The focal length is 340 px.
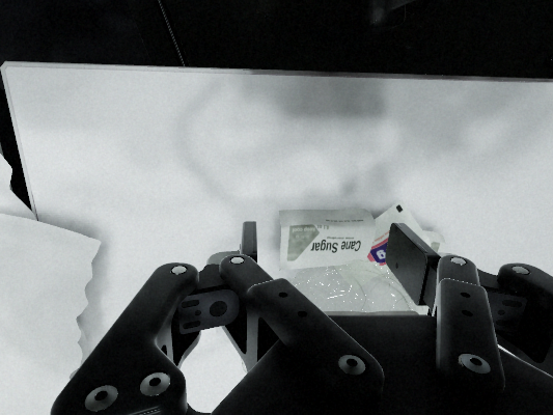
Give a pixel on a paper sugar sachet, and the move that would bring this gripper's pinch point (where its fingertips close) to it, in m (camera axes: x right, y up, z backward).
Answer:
[300, 233], offset (-0.009, -0.001, -0.020)

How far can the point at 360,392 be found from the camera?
0.06m

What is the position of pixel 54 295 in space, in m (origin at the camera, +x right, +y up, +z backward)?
(-0.113, -0.045, -0.174)

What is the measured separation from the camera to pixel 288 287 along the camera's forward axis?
0.09 m

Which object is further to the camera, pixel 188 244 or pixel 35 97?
pixel 188 244

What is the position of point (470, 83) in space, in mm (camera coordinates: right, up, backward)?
(106, 68, -189)

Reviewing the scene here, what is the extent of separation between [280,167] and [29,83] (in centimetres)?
12.4

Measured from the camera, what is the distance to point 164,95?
0.17 metres

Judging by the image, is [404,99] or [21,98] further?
[404,99]

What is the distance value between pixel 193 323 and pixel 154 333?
3.0cm

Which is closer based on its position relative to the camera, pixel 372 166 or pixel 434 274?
pixel 434 274

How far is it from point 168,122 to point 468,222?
190 millimetres

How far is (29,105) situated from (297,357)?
0.17 meters

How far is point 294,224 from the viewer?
0.625ft

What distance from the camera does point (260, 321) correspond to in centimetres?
9.3

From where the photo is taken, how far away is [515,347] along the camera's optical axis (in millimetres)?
115

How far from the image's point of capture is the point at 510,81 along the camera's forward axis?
193 millimetres

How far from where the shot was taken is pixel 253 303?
9.4cm
